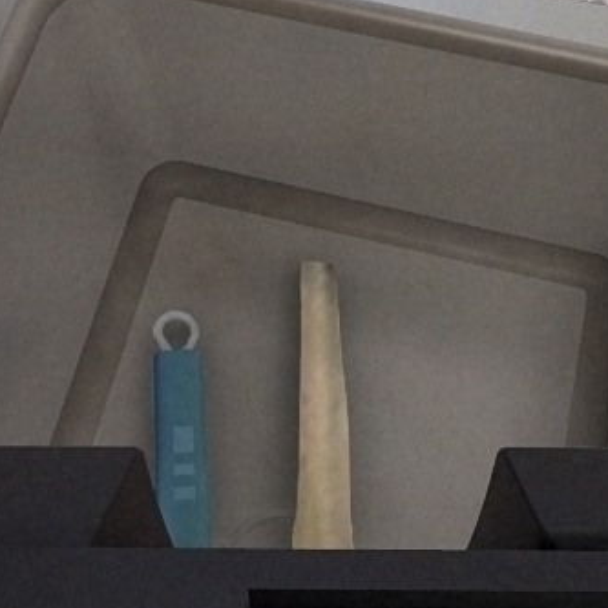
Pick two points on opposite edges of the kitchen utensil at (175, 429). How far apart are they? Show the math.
Physical size ≈ 1.3 cm
Opposite edges: (153, 430), (204, 428)
Apparent size = √((204 − 153)² + (430 − 428)²) = 51 px
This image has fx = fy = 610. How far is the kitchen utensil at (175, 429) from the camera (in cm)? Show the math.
Depth = focal length × physical size ÷ apparent size = 610 × 1.3 ÷ 51 = 15.5 cm
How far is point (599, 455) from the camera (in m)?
0.048
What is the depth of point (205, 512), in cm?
15.6
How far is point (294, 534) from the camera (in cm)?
14.6
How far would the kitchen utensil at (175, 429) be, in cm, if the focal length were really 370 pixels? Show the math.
Depth = focal length × physical size ÷ apparent size = 370 × 1.3 ÷ 51 = 9.4 cm
